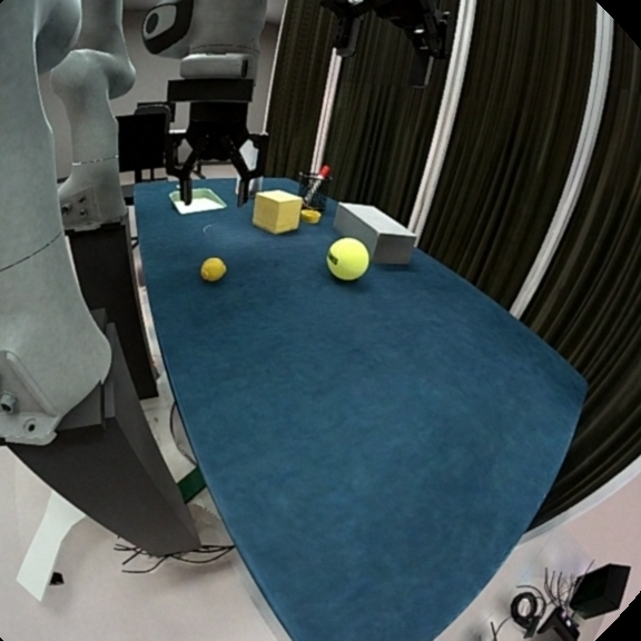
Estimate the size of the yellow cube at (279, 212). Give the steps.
Actual span ≈ 9.8 cm
Endpoints: (253, 208), (299, 215)
Span in the image = √((299 - 253)² + (215 - 208)²) = 47 px
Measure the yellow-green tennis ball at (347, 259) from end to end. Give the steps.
Actual span ≈ 6.4 cm
Endpoints: (347, 238), (347, 279)
Span in the image = 279 - 238 = 41 px
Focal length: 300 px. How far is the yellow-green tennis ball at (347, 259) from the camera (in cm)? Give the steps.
Distance from the camera = focal length · actual span / span in the image = 300 · 6.4 / 41 = 46.8 cm
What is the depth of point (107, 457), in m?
0.254
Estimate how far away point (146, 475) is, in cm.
30.4
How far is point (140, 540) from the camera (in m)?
0.450
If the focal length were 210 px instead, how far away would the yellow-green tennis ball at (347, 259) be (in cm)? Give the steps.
Distance from the camera = focal length · actual span / span in the image = 210 · 6.4 / 41 = 32.8 cm
